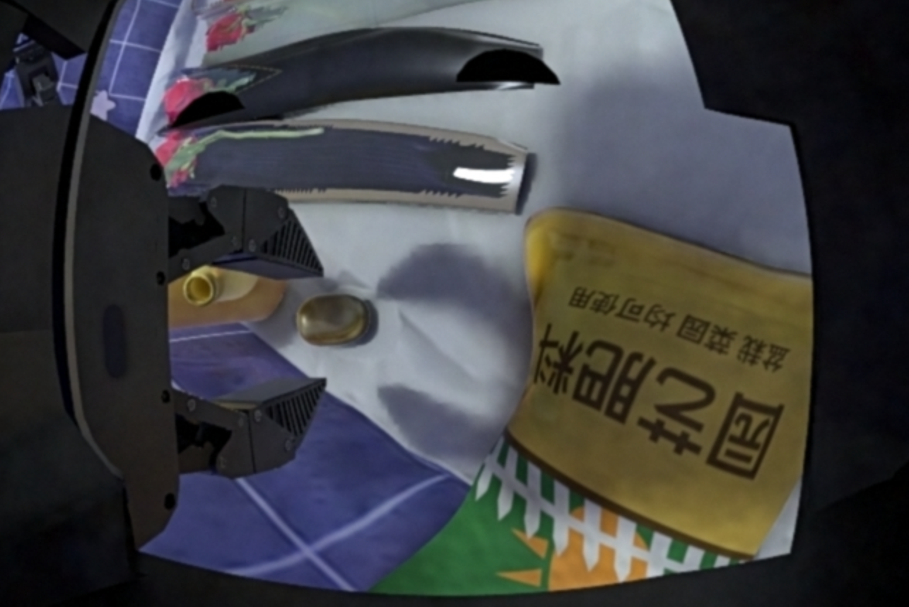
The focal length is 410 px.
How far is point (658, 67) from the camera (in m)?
0.14
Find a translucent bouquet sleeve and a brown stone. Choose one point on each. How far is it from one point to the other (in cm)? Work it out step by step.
Translucent bouquet sleeve: pixel (375, 0), depth ≈ 21.1 cm
Brown stone: pixel (345, 327), depth ≈ 23.9 cm
Difference across the image ≈ 23.2 cm
Depth difference = 23.9 - 21.1 = 2.8 cm
Distance = √(difference across the image² + depth difference²) = √(23.2² + 2.8²) = 23.4 cm
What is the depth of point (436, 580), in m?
0.16
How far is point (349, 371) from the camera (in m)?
0.26
